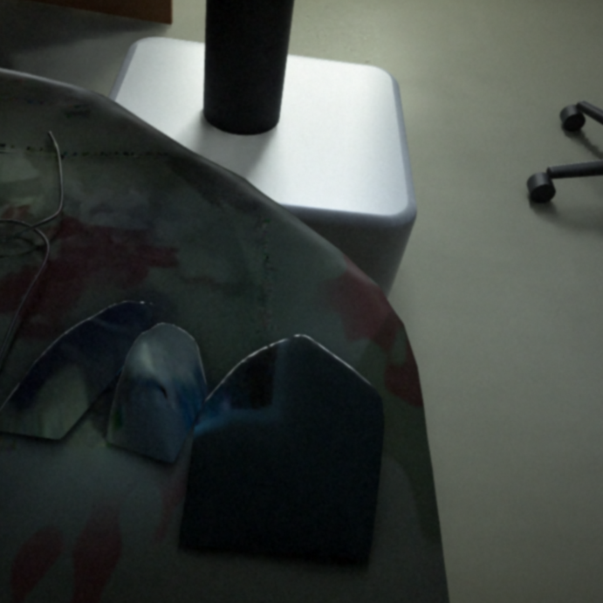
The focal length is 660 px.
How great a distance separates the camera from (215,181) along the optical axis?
27.35 inches

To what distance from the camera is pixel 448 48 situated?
76.24 inches

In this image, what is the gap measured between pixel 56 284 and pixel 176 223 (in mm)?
130

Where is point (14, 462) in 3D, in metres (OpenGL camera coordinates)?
(-0.200, -0.112, -0.461)

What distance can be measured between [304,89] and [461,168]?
0.505 metres

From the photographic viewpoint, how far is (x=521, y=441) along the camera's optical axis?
41.56 inches

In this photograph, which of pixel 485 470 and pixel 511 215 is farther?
pixel 511 215

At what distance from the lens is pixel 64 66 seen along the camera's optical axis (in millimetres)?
1604

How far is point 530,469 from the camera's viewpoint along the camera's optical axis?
1024 millimetres

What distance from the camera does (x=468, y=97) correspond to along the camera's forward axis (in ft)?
5.775

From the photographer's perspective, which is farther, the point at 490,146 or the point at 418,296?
the point at 490,146

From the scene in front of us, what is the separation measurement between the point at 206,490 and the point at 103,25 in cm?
163.8

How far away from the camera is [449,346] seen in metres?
1.167

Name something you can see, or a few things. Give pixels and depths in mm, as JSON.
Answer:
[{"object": "flat pointed panel", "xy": [57, 400], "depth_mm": 482}, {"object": "black office chair", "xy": [539, 190], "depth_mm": 1456}, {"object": "dark flat panel", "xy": [270, 428], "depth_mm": 486}, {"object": "pale flat rounded panel", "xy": [157, 420], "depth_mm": 479}]

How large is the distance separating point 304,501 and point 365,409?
0.305 feet

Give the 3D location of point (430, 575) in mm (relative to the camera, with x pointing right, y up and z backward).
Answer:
(88, -187, -457)

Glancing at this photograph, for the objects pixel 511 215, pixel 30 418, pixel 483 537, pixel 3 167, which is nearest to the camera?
pixel 30 418

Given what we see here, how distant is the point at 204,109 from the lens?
108.0 centimetres
